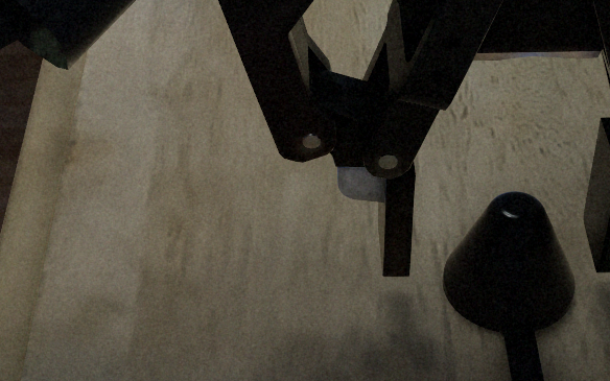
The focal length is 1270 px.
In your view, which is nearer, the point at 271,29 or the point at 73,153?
the point at 271,29

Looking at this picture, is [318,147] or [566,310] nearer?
[318,147]

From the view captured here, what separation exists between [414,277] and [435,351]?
0.03m

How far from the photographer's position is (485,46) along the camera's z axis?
0.28 metres

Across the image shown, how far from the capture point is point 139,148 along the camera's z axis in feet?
1.30

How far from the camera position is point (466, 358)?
332 millimetres

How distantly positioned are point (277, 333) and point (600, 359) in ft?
0.28

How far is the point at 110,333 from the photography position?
1.124 feet

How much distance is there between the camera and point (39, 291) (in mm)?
354

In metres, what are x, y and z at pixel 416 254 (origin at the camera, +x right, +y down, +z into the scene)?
(0.032, 0.018, 0.360)

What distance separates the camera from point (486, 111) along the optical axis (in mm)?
405

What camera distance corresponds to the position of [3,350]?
342 millimetres

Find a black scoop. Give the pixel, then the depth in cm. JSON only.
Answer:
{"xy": [528, 259], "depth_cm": 32.9}

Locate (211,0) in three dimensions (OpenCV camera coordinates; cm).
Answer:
(-3.3, -6.8, 45.4)

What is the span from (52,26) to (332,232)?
0.26m

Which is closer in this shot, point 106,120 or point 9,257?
point 9,257

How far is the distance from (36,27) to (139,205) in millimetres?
265

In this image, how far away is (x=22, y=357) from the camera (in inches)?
13.34
